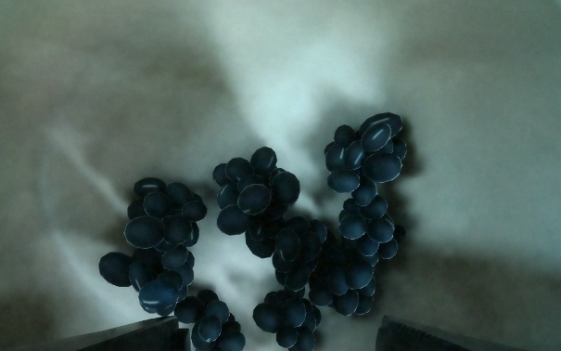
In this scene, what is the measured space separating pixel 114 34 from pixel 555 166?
11.5cm

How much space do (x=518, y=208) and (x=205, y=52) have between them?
0.320ft

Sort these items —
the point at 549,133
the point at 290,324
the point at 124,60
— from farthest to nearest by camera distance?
the point at 290,324, the point at 124,60, the point at 549,133

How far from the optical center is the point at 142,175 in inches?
5.14

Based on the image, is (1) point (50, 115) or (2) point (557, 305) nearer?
(2) point (557, 305)

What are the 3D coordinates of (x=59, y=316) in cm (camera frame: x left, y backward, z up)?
(7.4, -13.0, -4.7)

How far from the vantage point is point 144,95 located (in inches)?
4.76

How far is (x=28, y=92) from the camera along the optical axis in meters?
0.106

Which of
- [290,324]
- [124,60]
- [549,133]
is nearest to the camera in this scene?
[549,133]

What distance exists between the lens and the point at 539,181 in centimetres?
9.2

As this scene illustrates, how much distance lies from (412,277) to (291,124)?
0.069m

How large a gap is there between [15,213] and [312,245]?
92 mm

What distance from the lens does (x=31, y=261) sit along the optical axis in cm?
12.5

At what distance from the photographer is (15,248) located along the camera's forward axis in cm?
12.0

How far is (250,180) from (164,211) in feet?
0.092

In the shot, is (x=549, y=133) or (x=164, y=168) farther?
(x=164, y=168)

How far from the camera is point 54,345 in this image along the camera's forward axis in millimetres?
63

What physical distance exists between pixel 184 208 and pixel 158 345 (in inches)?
1.58

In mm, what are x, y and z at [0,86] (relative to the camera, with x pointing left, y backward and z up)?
(70, -98, 22)

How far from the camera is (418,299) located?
0.135 m

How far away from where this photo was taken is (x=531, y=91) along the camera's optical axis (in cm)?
8.0

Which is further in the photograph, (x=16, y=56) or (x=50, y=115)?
(x=50, y=115)

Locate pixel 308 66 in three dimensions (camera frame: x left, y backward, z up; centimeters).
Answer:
(-0.9, -12.1, 3.4)
